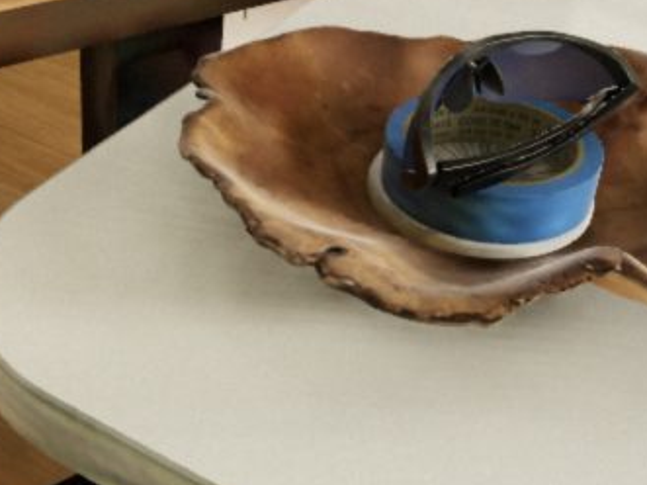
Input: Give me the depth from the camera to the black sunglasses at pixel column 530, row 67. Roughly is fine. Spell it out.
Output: forty-eight centimetres
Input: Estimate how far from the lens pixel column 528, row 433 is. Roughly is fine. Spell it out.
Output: thirty-eight centimetres
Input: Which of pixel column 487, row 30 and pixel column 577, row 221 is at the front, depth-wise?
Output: pixel column 577, row 221
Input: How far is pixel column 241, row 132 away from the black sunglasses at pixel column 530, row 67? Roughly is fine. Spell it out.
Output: fourteen centimetres
